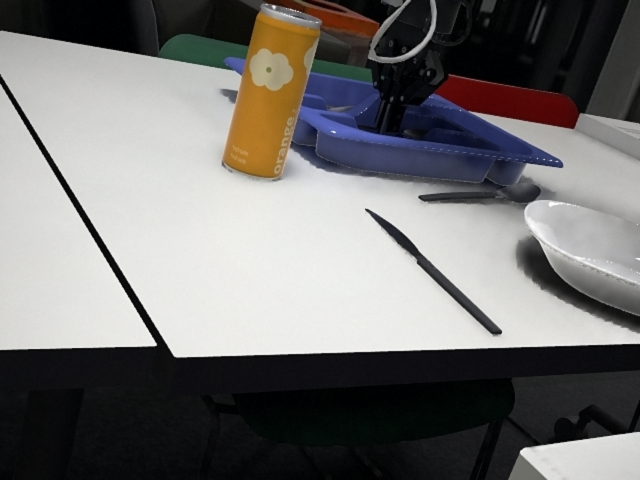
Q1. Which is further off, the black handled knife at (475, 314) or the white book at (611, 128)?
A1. the white book

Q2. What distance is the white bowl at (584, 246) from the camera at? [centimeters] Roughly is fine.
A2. ~81 centimetres

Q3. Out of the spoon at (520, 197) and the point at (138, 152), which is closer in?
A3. the point at (138, 152)

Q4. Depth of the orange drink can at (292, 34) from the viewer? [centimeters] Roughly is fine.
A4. ~71 centimetres

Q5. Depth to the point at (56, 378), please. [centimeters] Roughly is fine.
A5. ~42 centimetres

